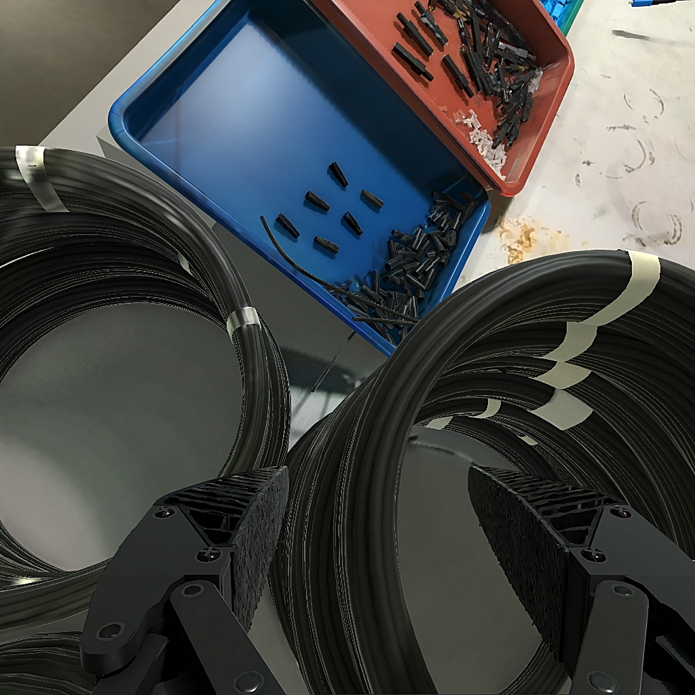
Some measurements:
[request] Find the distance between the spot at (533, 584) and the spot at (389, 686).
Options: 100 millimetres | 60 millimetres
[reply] 60 millimetres
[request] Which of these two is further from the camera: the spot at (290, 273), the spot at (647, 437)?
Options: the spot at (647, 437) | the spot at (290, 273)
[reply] the spot at (290, 273)
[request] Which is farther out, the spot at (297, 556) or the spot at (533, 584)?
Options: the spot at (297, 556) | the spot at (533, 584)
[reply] the spot at (297, 556)
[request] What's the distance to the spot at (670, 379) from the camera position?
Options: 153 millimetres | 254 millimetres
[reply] 254 millimetres
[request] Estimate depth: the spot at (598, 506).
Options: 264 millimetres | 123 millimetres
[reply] 123 millimetres
